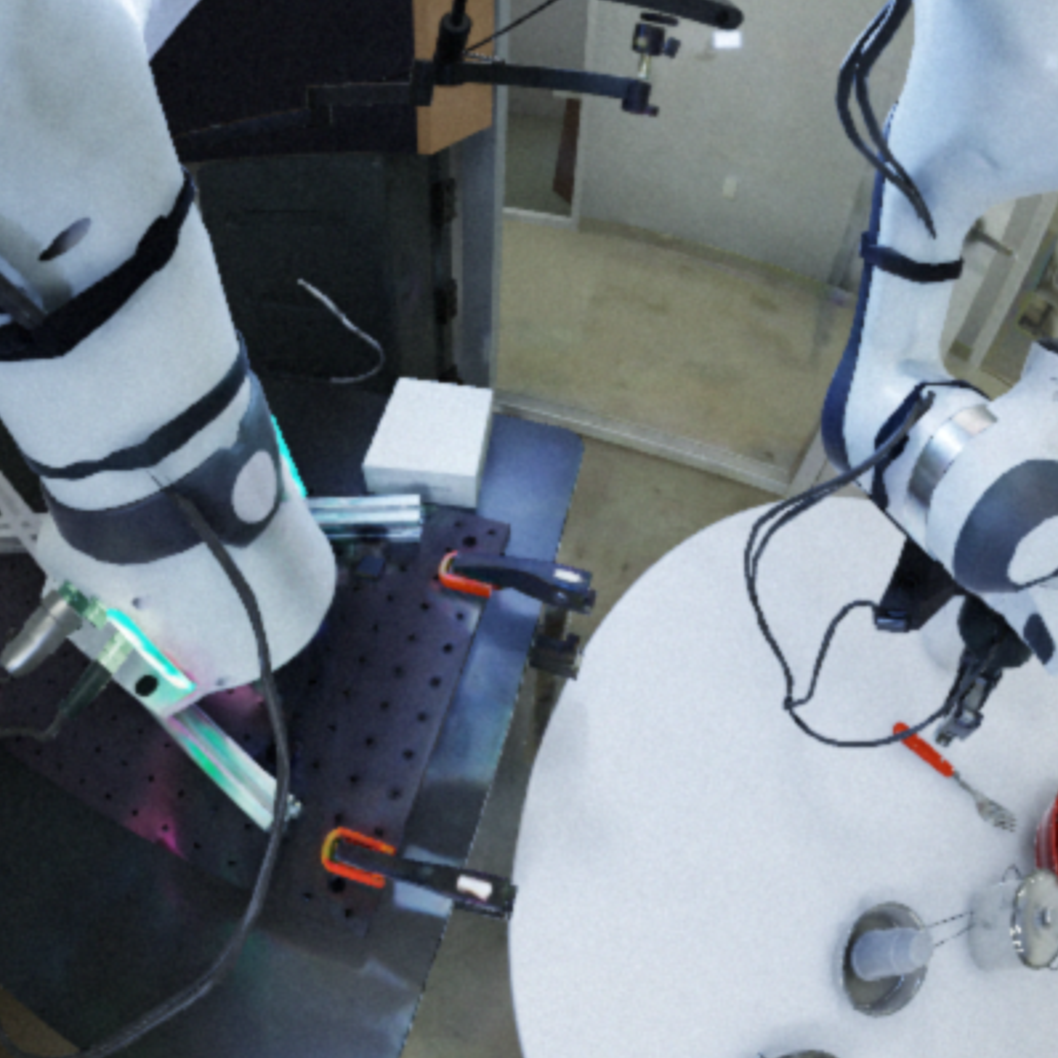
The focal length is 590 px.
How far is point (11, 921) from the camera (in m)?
0.27
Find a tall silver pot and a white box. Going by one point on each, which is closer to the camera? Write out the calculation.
Tall silver pot: at (995, 952), depth ≈ 29.1 cm
White box: at (418, 426), depth ≈ 46.6 cm
Comparison: 29.1 < 46.6
Closer: tall silver pot
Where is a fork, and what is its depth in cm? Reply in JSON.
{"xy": [931, 756], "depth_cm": 43.2}
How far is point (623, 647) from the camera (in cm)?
52.4
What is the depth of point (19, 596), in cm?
40.7
